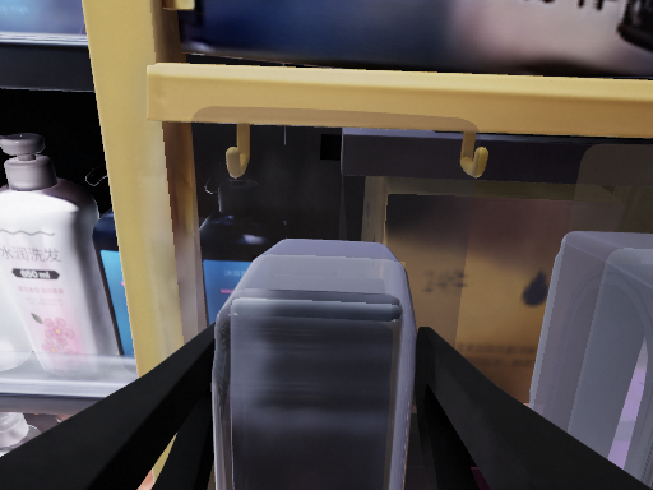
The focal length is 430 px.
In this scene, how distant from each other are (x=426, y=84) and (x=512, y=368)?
1.026 feet

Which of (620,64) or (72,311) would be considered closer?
(620,64)

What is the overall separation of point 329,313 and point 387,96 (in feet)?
0.30

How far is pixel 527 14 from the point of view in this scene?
17.7 cm

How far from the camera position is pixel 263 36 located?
16.2cm

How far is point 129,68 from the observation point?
0.15 metres

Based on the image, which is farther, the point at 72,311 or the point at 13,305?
the point at 13,305

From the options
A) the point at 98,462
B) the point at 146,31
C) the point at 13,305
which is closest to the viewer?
the point at 98,462

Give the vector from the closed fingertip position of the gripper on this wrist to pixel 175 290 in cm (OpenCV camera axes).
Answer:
(-6.4, -0.6, 7.0)

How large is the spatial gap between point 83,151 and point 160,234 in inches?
26.20

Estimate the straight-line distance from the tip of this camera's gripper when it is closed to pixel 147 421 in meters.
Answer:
0.06

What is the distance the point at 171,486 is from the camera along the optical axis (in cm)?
9.1

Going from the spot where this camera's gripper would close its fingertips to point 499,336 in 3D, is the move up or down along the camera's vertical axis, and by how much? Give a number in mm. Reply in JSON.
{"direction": "down", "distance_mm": 52}

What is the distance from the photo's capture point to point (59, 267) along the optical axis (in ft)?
1.18

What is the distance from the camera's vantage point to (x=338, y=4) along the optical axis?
163 mm

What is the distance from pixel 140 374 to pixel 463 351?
10.68 inches

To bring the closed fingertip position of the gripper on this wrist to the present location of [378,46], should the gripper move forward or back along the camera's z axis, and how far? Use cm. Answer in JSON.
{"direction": "forward", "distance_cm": 5.5}

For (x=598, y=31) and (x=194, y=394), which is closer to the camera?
(x=194, y=394)

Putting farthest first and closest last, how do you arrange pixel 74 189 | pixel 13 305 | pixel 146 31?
pixel 13 305
pixel 74 189
pixel 146 31

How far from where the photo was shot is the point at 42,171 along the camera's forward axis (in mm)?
344

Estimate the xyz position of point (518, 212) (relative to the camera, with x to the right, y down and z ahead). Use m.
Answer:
(0.141, -0.024, 0.318)

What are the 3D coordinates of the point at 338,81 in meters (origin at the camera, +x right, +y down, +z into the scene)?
(0.004, -0.058, 0.153)

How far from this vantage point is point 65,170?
2.437 feet

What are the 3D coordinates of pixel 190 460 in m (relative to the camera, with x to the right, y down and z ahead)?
(-0.029, 0.047, 0.094)

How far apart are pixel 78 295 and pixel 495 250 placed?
350 millimetres

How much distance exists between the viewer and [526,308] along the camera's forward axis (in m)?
0.36

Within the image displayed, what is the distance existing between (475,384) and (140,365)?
0.17 meters
